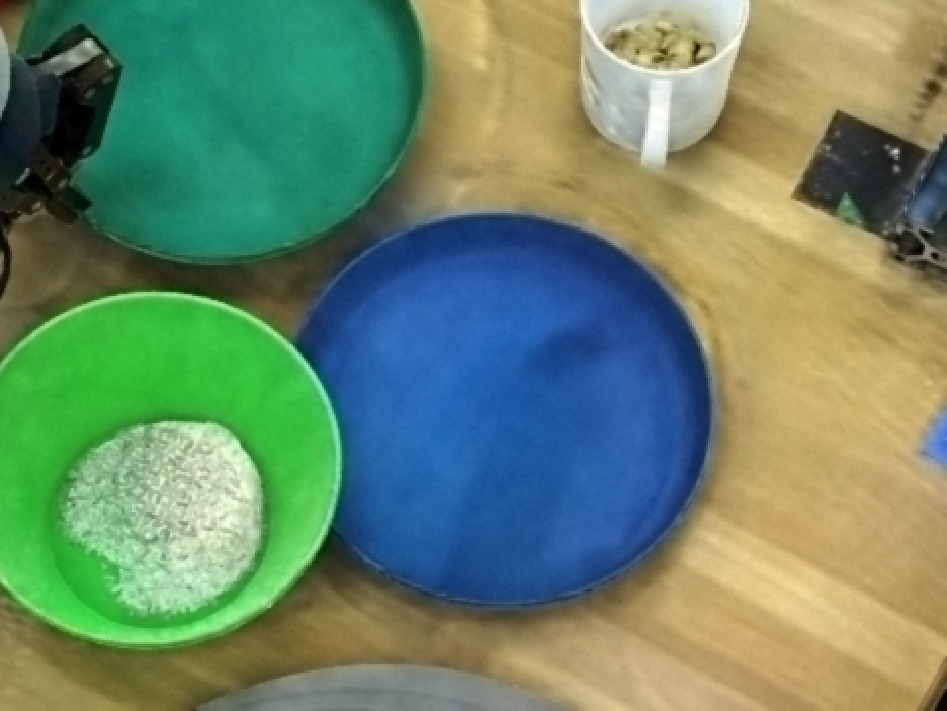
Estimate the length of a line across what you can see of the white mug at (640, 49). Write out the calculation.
Actual size ≈ 6.9 cm
Edges: (581, 49), (738, 49)
Size in pixels = 738 - 581 = 157 px
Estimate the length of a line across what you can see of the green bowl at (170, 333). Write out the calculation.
Actual size ≈ 15.1 cm
Edges: (150, 292), (150, 649)
Size in pixels = 649 - 292 = 357 px
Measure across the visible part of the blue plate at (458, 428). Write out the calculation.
Actual size ≈ 17.9 cm
Edges: (473, 212), (551, 603)
Size in pixels = sqrt((551 - 473)^2 + (603 - 212)^2) = 399 px
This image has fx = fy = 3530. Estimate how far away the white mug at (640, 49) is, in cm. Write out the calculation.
Distance = focal length * actual size / size in pixels = 3530 * 6.9 / 157 = 155.1 cm
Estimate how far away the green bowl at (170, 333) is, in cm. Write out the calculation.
Distance = focal length * actual size / size in pixels = 3530 * 15.1 / 357 = 149.3 cm
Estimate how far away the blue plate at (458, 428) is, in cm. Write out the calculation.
Distance = focal length * actual size / size in pixels = 3530 * 17.9 / 399 = 158.4 cm
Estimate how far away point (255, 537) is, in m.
1.49
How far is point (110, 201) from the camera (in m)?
1.56
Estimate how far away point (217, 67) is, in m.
1.59
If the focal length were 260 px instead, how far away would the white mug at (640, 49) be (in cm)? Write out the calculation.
Distance = focal length * actual size / size in pixels = 260 * 6.9 / 157 = 11.4 cm
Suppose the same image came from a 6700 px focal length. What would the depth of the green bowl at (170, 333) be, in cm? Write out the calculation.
Distance = focal length * actual size / size in pixels = 6700 * 15.1 / 357 = 283.4 cm
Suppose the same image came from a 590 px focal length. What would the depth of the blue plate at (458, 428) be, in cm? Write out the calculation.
Distance = focal length * actual size / size in pixels = 590 * 17.9 / 399 = 26.5 cm
